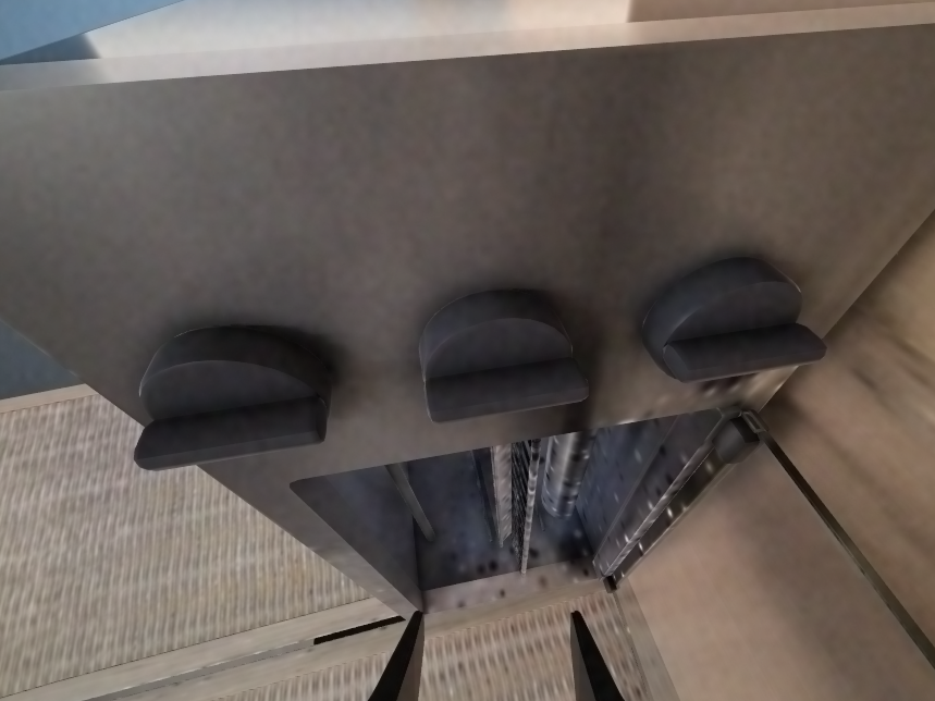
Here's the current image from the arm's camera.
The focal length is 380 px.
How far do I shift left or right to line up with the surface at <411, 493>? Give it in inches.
left by 3 in
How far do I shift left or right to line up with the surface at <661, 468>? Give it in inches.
right by 3 in
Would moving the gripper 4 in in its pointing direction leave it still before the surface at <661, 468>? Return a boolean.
false
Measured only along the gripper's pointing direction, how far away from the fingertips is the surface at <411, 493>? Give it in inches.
7 in
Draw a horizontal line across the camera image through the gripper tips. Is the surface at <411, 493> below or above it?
above
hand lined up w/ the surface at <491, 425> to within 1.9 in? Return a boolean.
false
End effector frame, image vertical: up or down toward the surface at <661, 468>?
up
